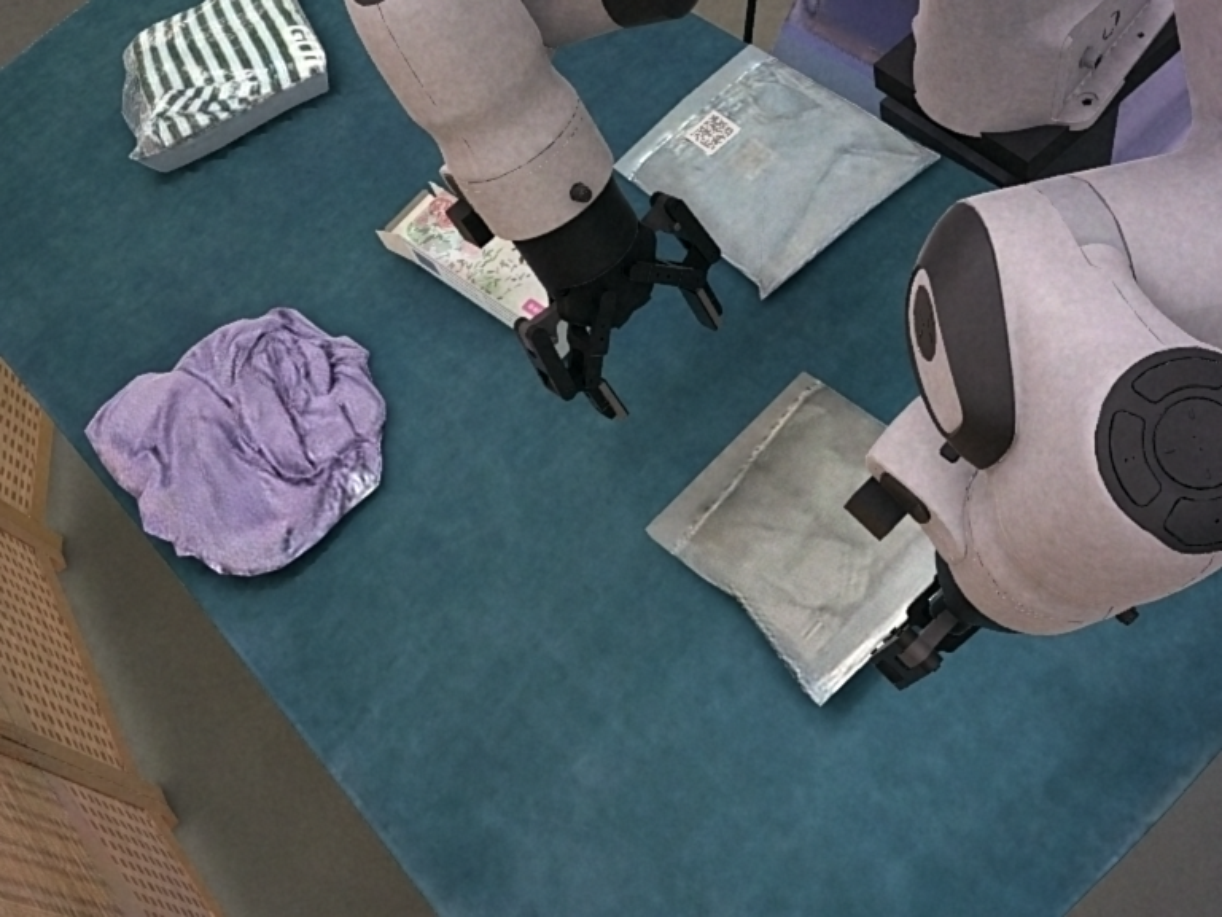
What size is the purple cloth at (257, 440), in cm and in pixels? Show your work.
Actual size ≈ 22.1 cm
Opposite edges: (140, 515), (368, 371)
Apparent size = √((368 - 140)² + (515 - 371)²) = 270 px
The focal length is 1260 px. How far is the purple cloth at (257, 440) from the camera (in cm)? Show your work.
Distance = focal length × actual size / apparent size = 1260 × 22.1 / 270 = 103.1 cm
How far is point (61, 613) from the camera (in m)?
1.85
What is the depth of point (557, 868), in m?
0.85
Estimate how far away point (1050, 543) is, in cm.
47.6
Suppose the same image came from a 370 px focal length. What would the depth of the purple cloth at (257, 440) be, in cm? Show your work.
Distance = focal length × actual size / apparent size = 370 × 22.1 / 270 = 30.3 cm
